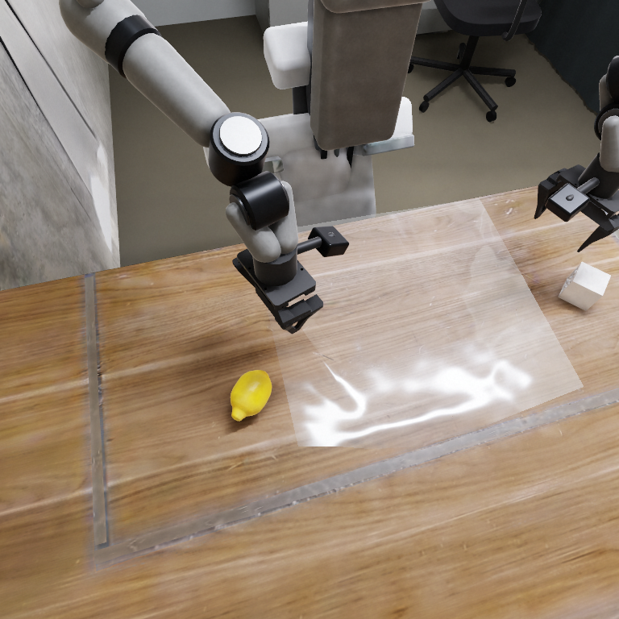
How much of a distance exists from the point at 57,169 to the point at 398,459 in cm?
136.0

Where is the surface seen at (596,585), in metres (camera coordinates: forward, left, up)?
(0.607, -0.387, -0.373)

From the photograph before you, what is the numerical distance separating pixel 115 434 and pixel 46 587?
0.678 feet

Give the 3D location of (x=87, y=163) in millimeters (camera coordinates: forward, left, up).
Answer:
(1760, 869, 573)

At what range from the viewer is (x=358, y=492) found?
0.66 metres

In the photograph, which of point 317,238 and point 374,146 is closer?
point 317,238

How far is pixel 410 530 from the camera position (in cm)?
63.5

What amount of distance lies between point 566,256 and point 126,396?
856 mm

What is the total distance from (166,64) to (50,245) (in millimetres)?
944

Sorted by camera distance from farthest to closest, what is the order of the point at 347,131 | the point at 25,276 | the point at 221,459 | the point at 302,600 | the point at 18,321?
the point at 25,276, the point at 347,131, the point at 18,321, the point at 221,459, the point at 302,600

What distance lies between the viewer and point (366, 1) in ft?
2.19

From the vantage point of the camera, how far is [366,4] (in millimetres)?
675

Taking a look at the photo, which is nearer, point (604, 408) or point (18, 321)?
point (604, 408)

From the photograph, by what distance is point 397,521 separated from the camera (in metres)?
0.64

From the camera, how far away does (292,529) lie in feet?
2.07

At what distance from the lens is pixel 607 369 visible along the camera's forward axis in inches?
30.26

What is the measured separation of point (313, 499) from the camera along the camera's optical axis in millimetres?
653
